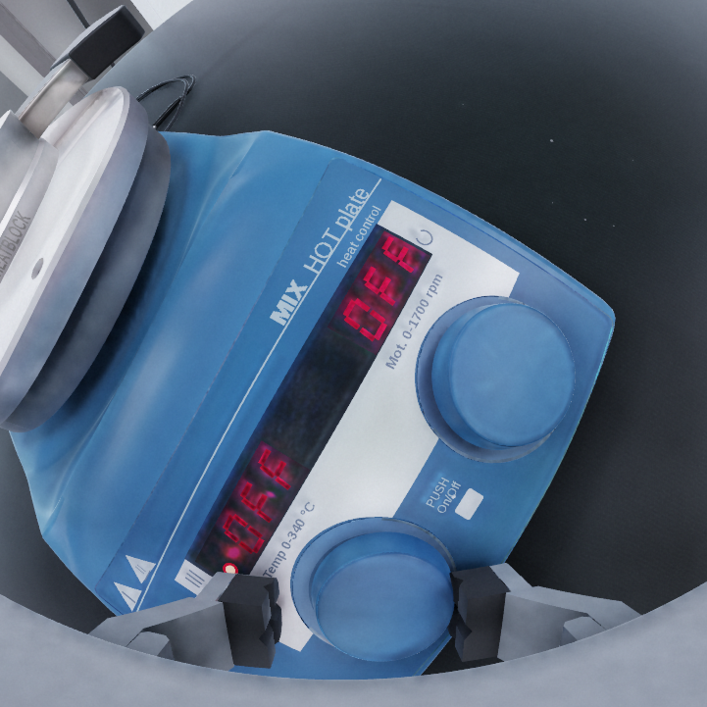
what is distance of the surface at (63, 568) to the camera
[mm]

It's 154 mm away.

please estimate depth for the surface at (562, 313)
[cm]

That's 9.1 cm.

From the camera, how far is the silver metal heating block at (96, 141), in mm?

I'd estimate 80 mm.

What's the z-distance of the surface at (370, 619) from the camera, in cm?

It's roughly 7.0 cm from the lens.

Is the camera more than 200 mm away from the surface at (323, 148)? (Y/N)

N.

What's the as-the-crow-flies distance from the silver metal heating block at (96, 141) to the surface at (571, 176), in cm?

It comes to 18.4 cm.

